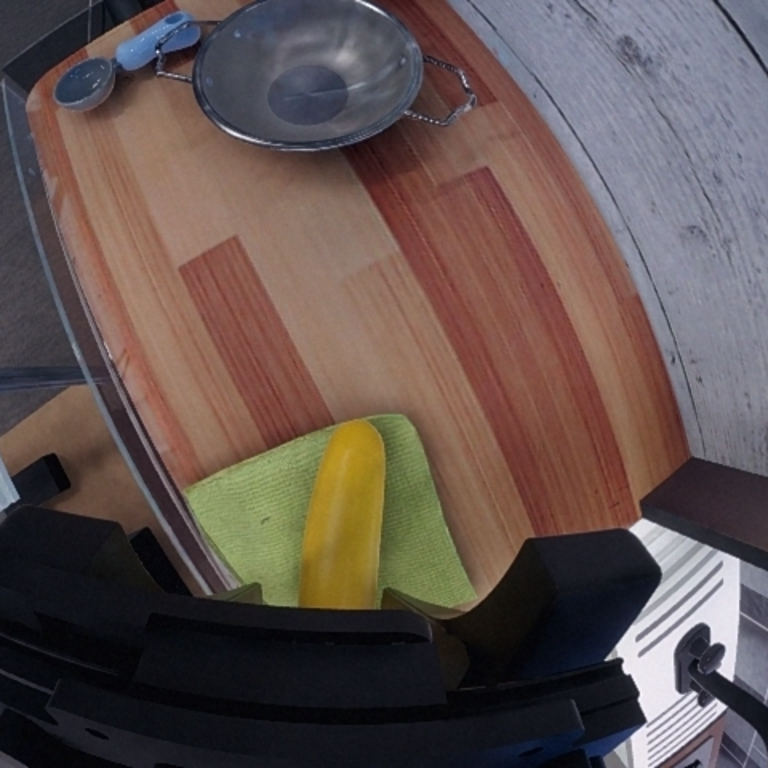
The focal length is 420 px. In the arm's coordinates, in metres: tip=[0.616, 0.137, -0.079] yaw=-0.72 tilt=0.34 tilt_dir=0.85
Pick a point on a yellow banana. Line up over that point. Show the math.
Yellow banana: at (351, 472)
Going straight down, the gripper lands at: (322, 572)
Gap right in the image ≈ 0.008 m
Gap up in the image ≈ 0.051 m
Image right, in the arm's axes = (cos(yaw), sin(yaw)) = (cos(-0.72), sin(-0.72)) = (0.752, -0.659)
Image up, in the arm's axes = (-sin(yaw), cos(yaw)) = (0.659, 0.752)
Move = gap right × image right + gap up × image up = 0.008 × (0.752, -0.659) + 0.051 × (0.659, 0.752) = (0.040, 0.033) m
New position = tip + move = (0.616, 0.137) + (0.040, 0.033) = (0.656, 0.170) m
Length of the move = √(0.040² + 0.033²) = 0.052 m
Lined up already (within 0.02 m)? 0.052 ≥ 0.02, so no
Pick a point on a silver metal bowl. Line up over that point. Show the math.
Silver metal bowl: at (362, 71)
Going straight down, the gripper lands at: (322, 572)
Gap right in the image ≈ 0.009 m
Gap up in the image ≈ 0.230 m
Image right, in the arm's axes = (cos(yaw), sin(yaw)) = (cos(-0.72), sin(-0.72)) = (0.752, -0.659)
Image up, in the arm's axes = (-sin(yaw), cos(yaw)) = (0.659, 0.752)
Move = gap right × image right + gap up × image up = 0.009 × (0.752, -0.659) + 0.230 × (0.659, 0.752) = (0.158, 0.167) m
New position = tip + move = (0.616, 0.137) + (0.158, 0.167) = (0.774, 0.304) m
Length of the move = √(0.158² + 0.167²) = 0.230 m
Lined up already (within 0.02 m)? 0.230 ≥ 0.02, so no
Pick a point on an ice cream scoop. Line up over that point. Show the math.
Ice cream scoop: at (93, 72)
Going straight down, the gripper lands at: (322, 572)
Gap right in the image ≈ -0.134 m
Gap up in the image ≈ 0.242 m
Image right, in the arm's axes = (cos(yaw), sin(yaw)) = (cos(-0.72), sin(-0.72)) = (0.752, -0.659)
Image up, in the arm's axes = (-sin(yaw), cos(yaw)) = (0.659, 0.752)
Move = gap right × image right + gap up × image up = -0.134 × (0.752, -0.659) + 0.242 × (0.659, 0.752) = (0.059, 0.270) m
New position = tip + move = (0.616, 0.137) + (0.059, 0.270) = (0.675, 0.407) m
Length of the move = √(0.059² + 0.270²) = 0.276 m
Lined up already (within 0.02 m)? 0.276 ≥ 0.02, so no
